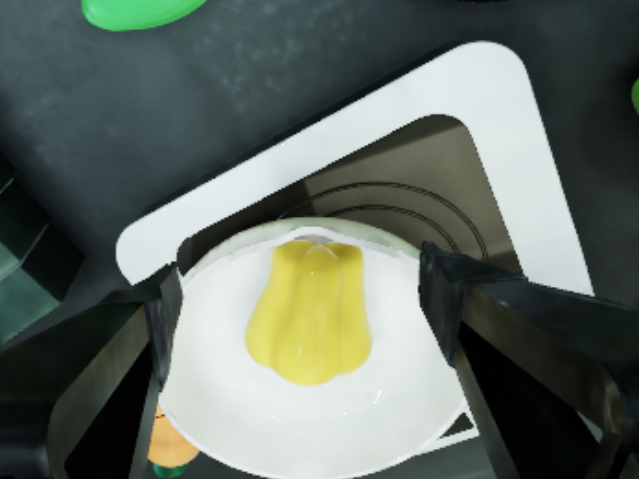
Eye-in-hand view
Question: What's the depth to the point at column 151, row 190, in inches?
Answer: Looks like 9.3in.

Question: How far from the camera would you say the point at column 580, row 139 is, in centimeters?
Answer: I'd estimate 23.8cm.

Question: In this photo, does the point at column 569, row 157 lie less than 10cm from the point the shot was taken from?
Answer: No

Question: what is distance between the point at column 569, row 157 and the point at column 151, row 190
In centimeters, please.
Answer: Around 16.6cm, point to point.

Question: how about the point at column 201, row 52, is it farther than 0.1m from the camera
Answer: Yes

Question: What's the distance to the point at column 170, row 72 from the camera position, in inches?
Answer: 8.4in or so.

